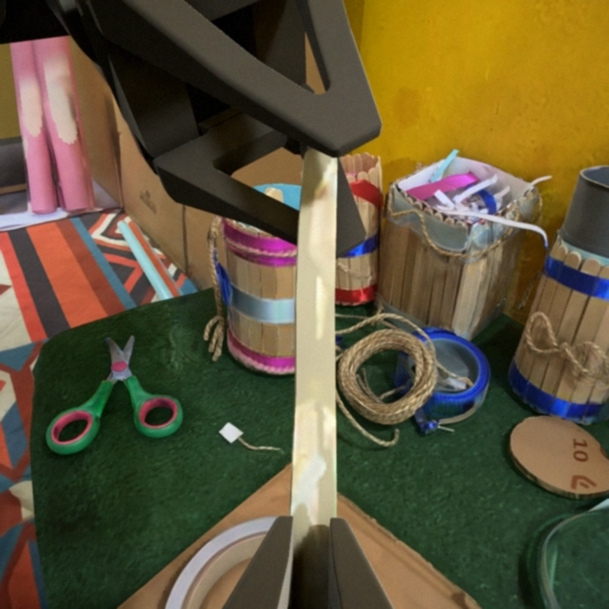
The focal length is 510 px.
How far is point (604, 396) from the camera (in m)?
0.333
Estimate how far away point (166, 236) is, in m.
1.116
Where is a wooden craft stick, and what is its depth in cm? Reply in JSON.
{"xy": [308, 325], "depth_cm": 12.4}
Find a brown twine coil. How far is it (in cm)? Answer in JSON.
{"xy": [346, 367], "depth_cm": 36.2}
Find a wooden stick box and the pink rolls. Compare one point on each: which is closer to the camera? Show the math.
Wooden stick box: at (416, 266), depth ≈ 39.1 cm
Pink rolls: at (42, 109), depth ≈ 119.3 cm
Depths: 39.1 < 119.3
Closer to the camera: wooden stick box
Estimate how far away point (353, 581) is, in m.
0.075
